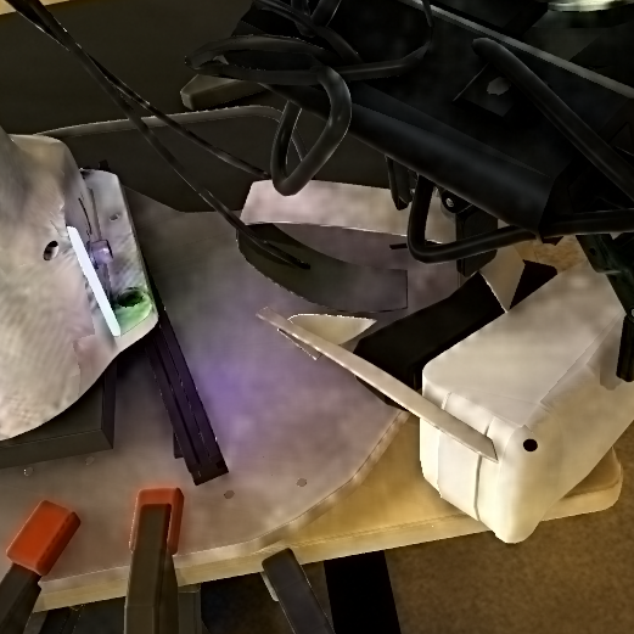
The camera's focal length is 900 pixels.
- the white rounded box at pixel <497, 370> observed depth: 434 mm.
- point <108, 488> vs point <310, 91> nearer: Point <310, 91>.
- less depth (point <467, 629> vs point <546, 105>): Point <546, 105>.
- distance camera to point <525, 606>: 1202 mm.
